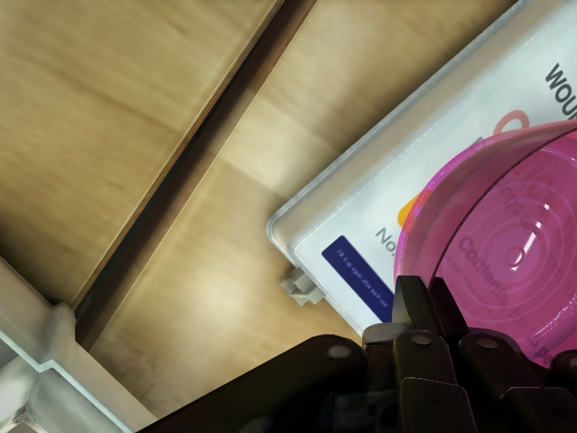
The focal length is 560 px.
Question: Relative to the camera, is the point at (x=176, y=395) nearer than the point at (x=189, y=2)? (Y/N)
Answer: N.

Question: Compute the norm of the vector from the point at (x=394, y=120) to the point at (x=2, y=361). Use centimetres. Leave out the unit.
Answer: 16.8

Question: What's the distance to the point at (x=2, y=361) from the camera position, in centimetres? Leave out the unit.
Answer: 21.0

